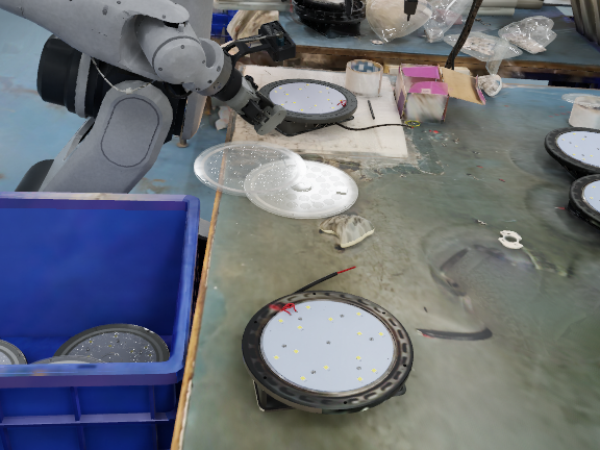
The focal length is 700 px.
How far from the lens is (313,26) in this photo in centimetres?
192.8

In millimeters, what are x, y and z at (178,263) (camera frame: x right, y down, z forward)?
(-217, 68, 1278)

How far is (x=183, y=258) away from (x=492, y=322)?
0.459 metres

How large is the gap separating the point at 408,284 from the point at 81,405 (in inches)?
18.43

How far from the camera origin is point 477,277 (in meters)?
1.035

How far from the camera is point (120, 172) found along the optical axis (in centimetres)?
147.4

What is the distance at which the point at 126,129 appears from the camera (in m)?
1.418

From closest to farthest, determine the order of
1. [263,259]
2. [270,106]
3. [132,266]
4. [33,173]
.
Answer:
[263,259] < [270,106] < [132,266] < [33,173]

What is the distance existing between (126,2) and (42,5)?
11.5cm

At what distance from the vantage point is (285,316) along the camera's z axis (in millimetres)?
868

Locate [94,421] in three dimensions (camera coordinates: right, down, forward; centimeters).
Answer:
(-26.2, 25.0, 91.3)

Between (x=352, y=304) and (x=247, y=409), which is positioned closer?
(x=247, y=409)

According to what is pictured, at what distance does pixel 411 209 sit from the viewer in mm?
1187

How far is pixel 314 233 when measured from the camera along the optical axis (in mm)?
1107

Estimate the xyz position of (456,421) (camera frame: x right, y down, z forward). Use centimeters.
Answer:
(18.0, 22.6, 80.0)

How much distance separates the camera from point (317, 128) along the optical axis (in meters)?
1.398

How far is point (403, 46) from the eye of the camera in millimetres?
1896

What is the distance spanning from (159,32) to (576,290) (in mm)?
702

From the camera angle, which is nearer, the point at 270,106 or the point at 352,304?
the point at 352,304

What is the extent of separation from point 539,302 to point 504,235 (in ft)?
0.540

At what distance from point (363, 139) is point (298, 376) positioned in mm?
699

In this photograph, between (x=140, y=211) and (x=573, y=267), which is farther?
(x=140, y=211)

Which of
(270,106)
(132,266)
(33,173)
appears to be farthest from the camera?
(33,173)
